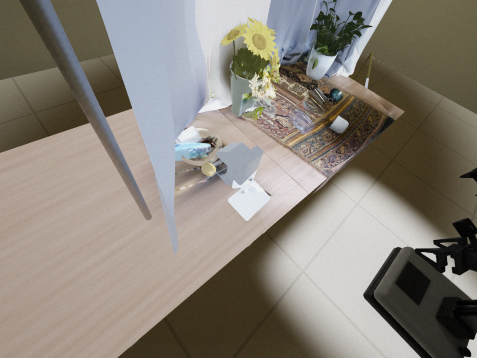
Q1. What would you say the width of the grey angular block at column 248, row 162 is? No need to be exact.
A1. 0.16 m or so.

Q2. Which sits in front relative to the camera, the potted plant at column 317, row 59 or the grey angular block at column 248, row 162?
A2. It looks like the grey angular block is nearer.

